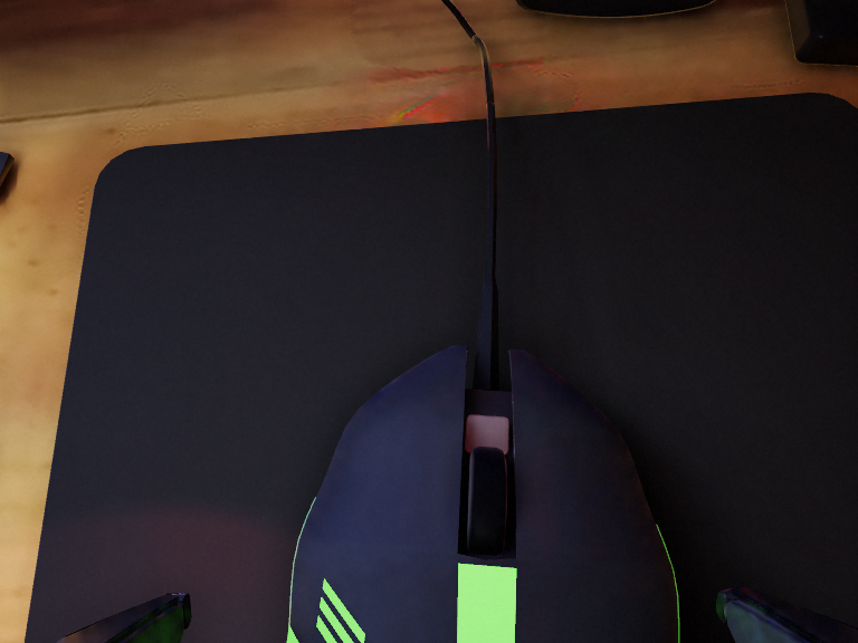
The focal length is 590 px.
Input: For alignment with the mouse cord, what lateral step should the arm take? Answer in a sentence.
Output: The lateral offset of the mouse cord from the gripper fingertips is 9 mm to the right.
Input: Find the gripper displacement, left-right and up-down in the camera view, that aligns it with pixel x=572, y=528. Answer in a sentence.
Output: The horizontal and vertical correction to target pixel x=572, y=528 is 19 mm to the right and 9 mm up.
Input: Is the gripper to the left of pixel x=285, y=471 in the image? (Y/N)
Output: N
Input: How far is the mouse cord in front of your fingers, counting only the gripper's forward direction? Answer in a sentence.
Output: Moving straight along its axis, the tool tip reaches the level of the mouse cord after 44 mm.
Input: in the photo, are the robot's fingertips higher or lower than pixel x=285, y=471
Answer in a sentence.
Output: The robot's fingertips are lower in the photo.
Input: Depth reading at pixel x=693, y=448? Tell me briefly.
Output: The depth of pixel x=693, y=448 is 130 mm.
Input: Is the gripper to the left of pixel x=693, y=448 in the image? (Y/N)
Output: Y
